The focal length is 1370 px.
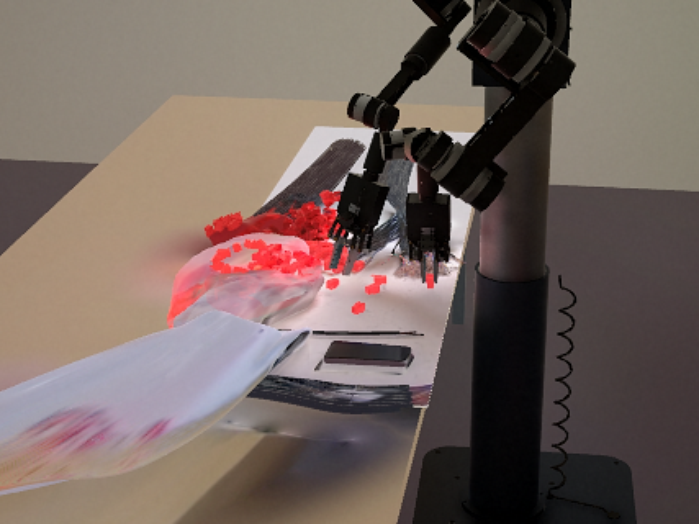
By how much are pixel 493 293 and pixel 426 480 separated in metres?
0.58

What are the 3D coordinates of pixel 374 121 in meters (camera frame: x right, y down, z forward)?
(0.054, -0.306, 2.996)

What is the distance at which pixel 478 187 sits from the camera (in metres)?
2.42

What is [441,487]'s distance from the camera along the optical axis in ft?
10.40

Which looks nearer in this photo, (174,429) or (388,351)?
(174,429)

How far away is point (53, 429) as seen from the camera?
234.6 cm

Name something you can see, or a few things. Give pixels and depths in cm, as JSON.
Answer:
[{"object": "black smartphone", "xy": [362, 351], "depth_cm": 274.1}, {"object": "white plastic bag", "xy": [94, 410], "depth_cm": 240.8}, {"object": "black cables", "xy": [374, 395], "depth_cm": 254.0}]

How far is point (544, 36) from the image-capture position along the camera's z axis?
2.28 m

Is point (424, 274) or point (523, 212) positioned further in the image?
point (424, 274)

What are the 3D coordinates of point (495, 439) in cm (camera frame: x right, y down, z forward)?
(31.5, 38.4, 296.4)

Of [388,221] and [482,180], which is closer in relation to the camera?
[482,180]

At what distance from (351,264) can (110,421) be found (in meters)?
0.84

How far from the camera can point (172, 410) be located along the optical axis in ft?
7.98

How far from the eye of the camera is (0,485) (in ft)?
7.19

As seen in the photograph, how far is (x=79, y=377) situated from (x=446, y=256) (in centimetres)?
86.6

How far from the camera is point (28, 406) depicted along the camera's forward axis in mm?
2413

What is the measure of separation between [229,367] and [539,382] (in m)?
0.73

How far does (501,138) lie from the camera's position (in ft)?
7.78
